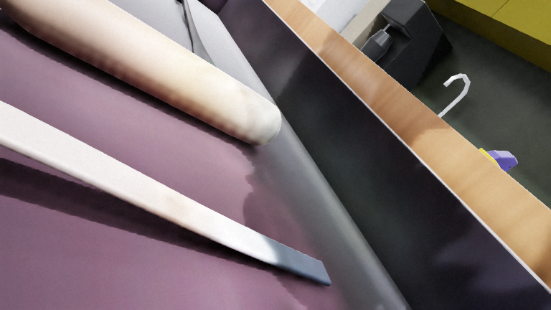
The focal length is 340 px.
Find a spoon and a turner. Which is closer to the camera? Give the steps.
Spoon: at (191, 212), depth ≈ 8.6 cm
Turner: at (120, 57), depth ≈ 11.6 cm
Comparison: 8.6 < 11.6
Closer: spoon
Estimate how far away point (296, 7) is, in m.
0.34
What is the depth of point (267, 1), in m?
0.39
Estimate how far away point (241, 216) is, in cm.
11.9
